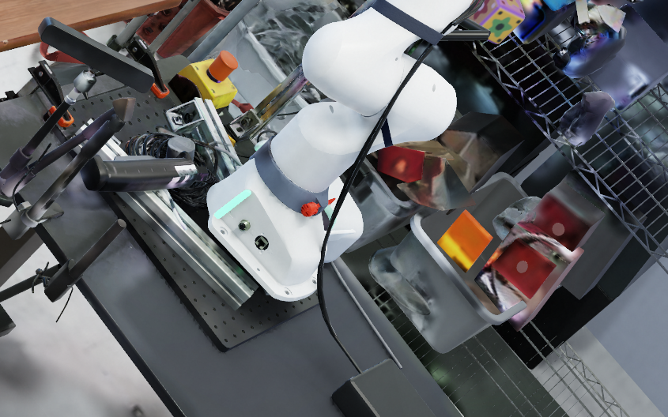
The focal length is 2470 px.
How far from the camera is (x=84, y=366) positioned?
4.60 m

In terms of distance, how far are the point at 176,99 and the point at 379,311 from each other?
18.82 inches

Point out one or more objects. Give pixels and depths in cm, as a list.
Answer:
- dark grey handle (149,174): 367.4 cm
- yellow emergency stop box (216,89): 400.3 cm

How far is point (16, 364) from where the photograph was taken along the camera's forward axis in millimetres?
4483

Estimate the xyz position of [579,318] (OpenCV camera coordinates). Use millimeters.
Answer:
(550, 247, 5533)

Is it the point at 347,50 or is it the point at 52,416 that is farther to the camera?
the point at 52,416

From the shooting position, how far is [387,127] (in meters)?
3.61

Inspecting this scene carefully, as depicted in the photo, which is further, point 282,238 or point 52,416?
point 52,416

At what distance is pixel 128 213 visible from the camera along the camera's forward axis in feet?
12.17

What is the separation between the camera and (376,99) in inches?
140.38

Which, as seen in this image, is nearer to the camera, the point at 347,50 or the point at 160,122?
the point at 347,50

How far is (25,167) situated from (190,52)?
2065mm

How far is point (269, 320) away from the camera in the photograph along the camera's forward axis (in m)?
3.78

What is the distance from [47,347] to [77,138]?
1.16m

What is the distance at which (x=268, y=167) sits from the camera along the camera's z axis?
3.67 meters

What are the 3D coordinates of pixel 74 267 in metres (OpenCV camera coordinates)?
(-0.372, 0.084, 3.536)

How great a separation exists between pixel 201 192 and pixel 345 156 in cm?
28.9

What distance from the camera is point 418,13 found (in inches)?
139.54
